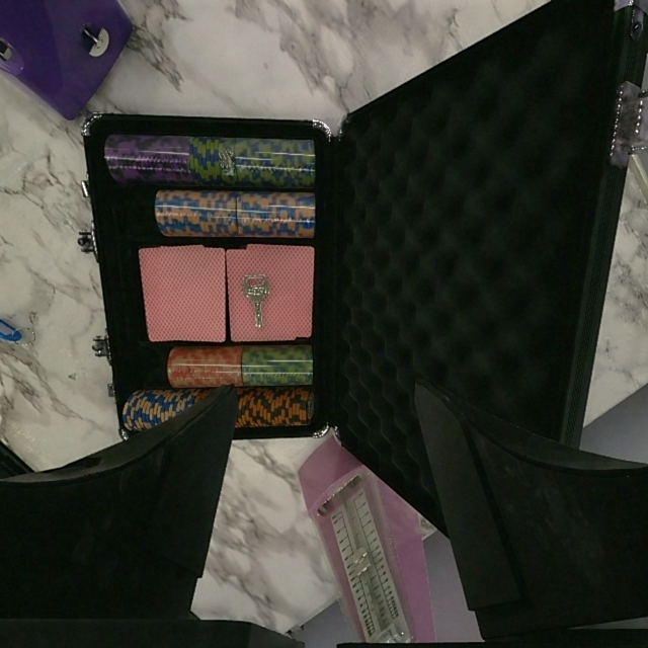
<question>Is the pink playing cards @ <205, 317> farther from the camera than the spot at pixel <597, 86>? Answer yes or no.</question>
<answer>yes</answer>
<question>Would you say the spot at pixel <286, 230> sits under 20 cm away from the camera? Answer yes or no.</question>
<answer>no</answer>
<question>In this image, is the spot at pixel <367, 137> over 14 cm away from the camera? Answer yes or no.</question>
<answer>yes</answer>
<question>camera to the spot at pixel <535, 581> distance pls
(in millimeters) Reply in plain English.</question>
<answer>Looking through the camera, the spot at pixel <535, 581> is about 69 mm away.</answer>
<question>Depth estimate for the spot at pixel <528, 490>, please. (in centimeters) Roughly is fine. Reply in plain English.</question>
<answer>Looking through the camera, the spot at pixel <528, 490> is about 7 cm away.</answer>
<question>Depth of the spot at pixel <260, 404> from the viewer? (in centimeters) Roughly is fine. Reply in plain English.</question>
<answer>The range from the camera to the spot at pixel <260, 404> is 35 cm.</answer>
